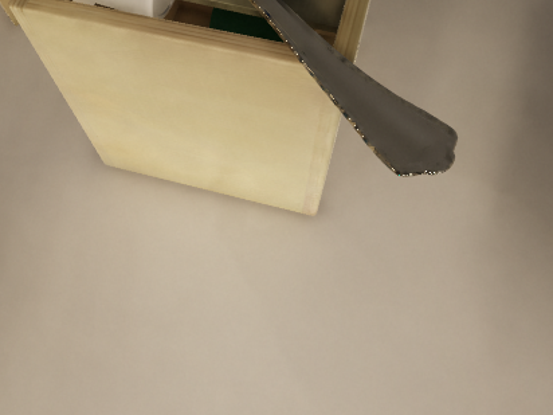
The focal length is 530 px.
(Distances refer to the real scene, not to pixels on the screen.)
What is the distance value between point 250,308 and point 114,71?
15.0cm

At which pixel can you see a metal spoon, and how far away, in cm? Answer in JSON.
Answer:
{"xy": [392, 120], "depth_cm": 18.1}

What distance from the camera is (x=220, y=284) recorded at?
0.307m

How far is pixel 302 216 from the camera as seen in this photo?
0.324 meters

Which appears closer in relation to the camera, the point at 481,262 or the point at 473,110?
the point at 481,262

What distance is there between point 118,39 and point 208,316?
161 millimetres

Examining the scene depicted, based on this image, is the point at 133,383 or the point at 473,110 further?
the point at 473,110

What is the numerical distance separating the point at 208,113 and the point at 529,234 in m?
0.204

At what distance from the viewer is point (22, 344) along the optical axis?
290 millimetres

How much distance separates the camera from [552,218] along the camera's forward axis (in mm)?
327

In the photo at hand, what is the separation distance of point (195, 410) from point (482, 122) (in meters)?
0.250

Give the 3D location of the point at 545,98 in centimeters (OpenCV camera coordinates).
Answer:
(17.2, -7.0, 35.9)

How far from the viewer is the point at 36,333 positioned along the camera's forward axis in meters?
0.293

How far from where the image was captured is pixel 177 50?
8.05 inches

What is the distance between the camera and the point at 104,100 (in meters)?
0.256

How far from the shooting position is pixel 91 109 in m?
0.269

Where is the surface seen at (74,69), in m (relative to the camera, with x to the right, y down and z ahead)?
(-0.094, -0.064, 0.236)

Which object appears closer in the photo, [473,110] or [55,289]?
[55,289]
